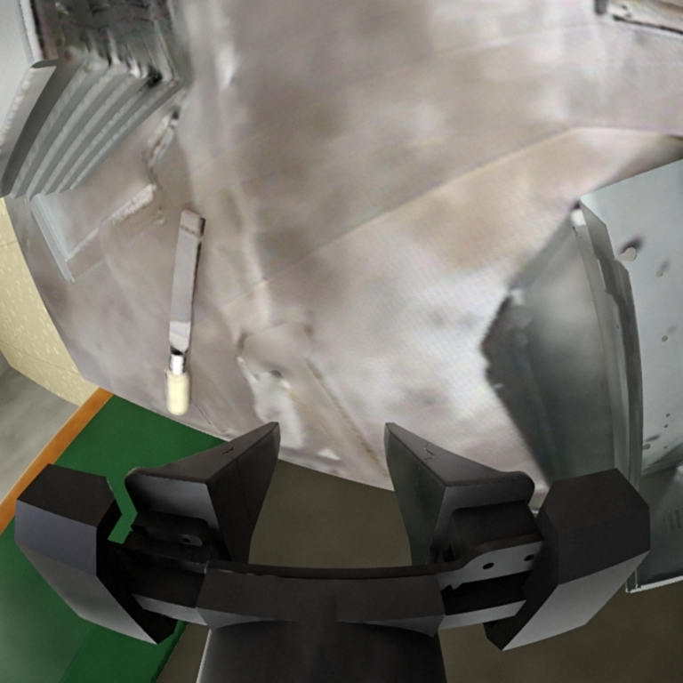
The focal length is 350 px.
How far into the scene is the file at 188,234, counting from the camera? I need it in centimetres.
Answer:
about 22.8 cm
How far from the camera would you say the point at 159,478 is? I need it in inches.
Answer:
about 3.3 in
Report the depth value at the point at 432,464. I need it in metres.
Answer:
about 0.099 m
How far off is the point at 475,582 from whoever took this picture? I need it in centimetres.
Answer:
about 7.7 cm
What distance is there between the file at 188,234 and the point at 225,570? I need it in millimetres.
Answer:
about 220 mm
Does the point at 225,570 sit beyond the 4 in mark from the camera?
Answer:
no
